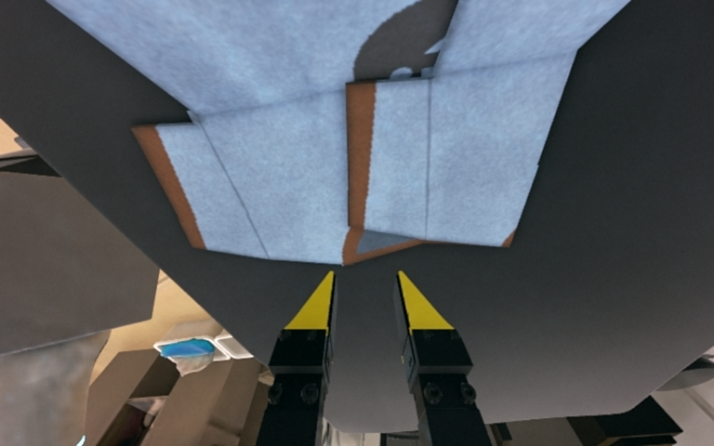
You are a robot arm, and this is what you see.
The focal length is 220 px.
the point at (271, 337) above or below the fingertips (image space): below
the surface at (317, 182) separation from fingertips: 8.7cm
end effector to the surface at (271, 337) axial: 7.8cm
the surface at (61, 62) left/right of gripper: left
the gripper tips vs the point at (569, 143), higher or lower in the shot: lower
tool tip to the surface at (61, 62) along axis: 7.7cm
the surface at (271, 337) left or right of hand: left
